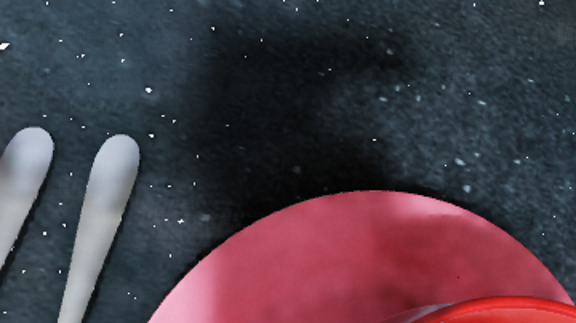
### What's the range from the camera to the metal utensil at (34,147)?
215 mm

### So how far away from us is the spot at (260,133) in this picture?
242 mm

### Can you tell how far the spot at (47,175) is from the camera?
218 mm

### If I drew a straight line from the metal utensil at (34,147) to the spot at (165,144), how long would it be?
51 mm

